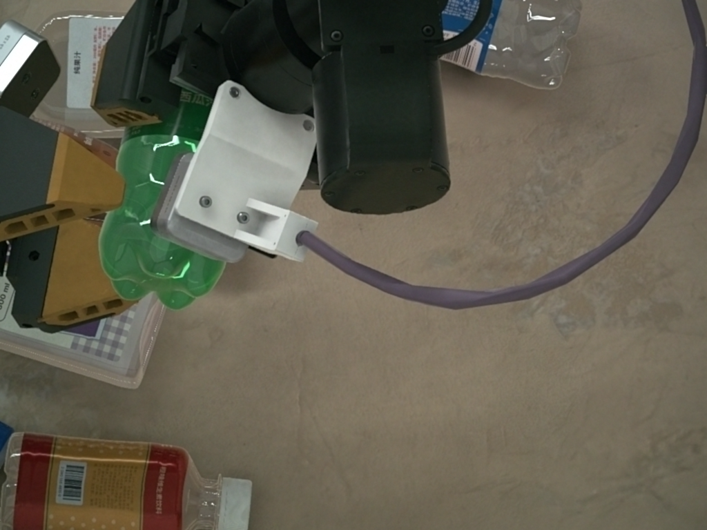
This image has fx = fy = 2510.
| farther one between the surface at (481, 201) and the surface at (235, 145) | surface at (481, 201) |
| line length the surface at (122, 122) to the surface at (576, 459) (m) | 0.35 |
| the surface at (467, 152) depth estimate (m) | 1.44 |
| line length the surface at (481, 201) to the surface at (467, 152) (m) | 0.03 |
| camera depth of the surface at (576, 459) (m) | 1.40 |
